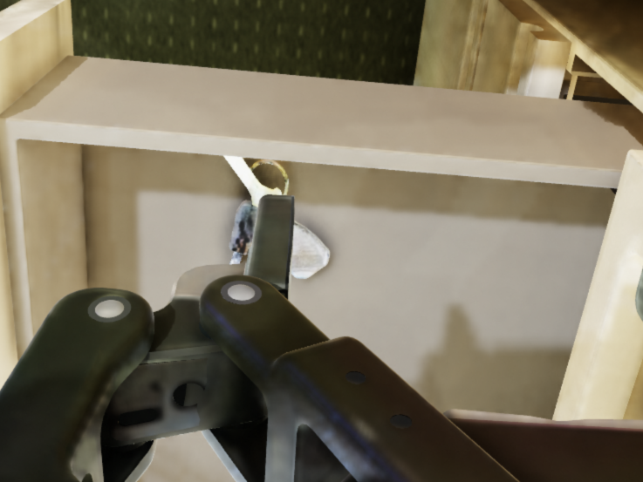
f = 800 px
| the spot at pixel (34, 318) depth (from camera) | 14.1 in |
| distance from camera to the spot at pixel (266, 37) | 37.1 in |
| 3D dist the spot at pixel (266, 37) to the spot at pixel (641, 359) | 28.6 in |
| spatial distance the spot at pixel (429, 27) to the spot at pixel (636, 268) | 21.9 in |
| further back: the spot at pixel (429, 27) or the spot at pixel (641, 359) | the spot at pixel (429, 27) |
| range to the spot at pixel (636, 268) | 11.2 in |
